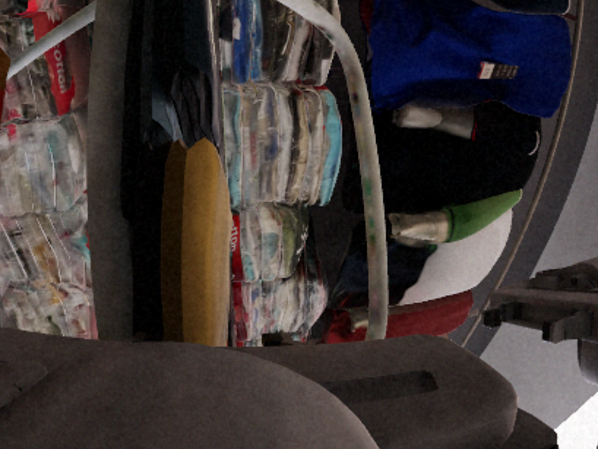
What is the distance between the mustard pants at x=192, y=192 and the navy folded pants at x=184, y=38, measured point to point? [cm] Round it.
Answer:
My estimate is 8 cm.
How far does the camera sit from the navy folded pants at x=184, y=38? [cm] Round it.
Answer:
Around 16 cm.
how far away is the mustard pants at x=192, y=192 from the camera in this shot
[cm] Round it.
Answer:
Its depth is about 14 cm.
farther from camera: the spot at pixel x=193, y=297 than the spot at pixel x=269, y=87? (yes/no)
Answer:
No.
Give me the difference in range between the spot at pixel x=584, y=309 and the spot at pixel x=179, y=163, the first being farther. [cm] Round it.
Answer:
That's about 11 cm.
